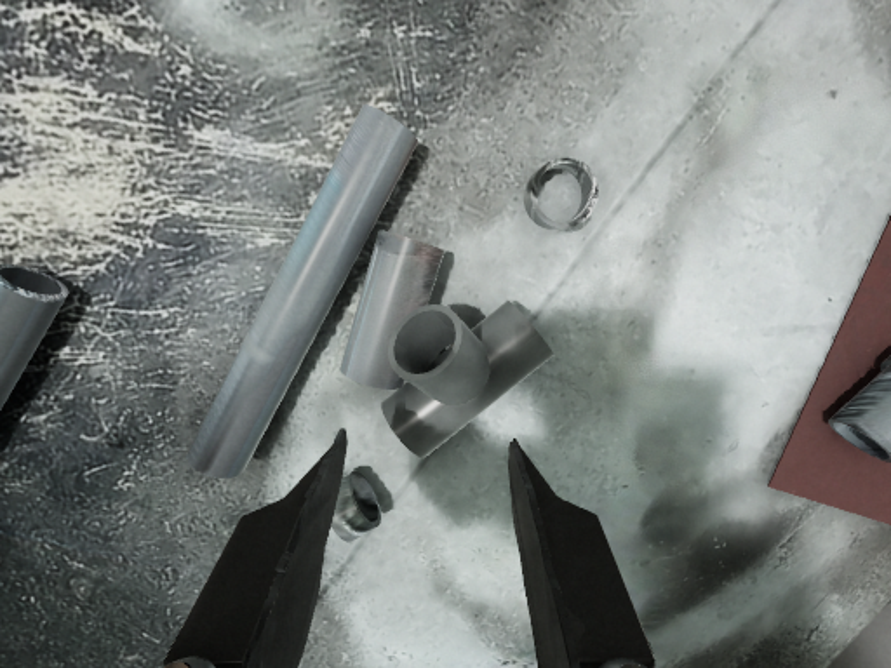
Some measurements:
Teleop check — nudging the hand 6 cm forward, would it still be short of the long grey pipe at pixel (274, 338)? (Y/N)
N.
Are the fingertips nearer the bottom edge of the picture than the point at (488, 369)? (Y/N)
Y.
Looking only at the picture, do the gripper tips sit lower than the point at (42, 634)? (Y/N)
N.
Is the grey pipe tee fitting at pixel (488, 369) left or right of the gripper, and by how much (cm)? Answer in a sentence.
The lateral move that lines the hand up with the grey pipe tee fitting at pixel (488, 369) is 2.0 cm to the right.
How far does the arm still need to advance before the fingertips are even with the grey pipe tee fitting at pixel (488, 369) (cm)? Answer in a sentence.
The axial distance from the jaws to the grey pipe tee fitting at pixel (488, 369) is 3.4 cm.
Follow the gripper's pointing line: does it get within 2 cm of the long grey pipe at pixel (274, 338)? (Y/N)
N.
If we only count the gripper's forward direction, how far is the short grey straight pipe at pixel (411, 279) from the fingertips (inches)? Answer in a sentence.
For the fingertips to be even with the short grey straight pipe at pixel (411, 279), the arm must advance 1.7 in.
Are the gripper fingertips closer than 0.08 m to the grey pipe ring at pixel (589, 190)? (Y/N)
N.
